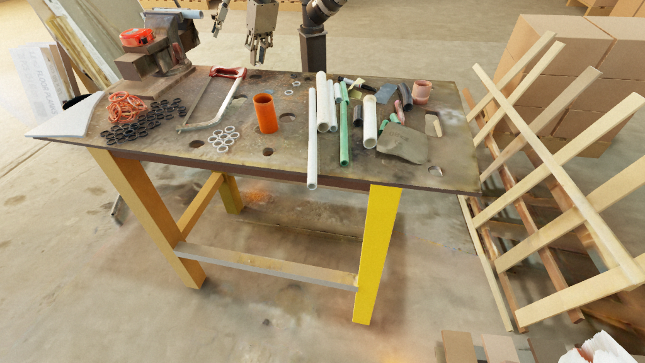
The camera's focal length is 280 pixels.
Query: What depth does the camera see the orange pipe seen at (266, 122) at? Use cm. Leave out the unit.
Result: 70.8
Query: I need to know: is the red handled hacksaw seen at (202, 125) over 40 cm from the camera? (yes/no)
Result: yes
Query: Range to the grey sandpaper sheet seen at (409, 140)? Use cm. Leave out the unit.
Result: 67.4
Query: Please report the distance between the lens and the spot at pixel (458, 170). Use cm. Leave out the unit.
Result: 61.8
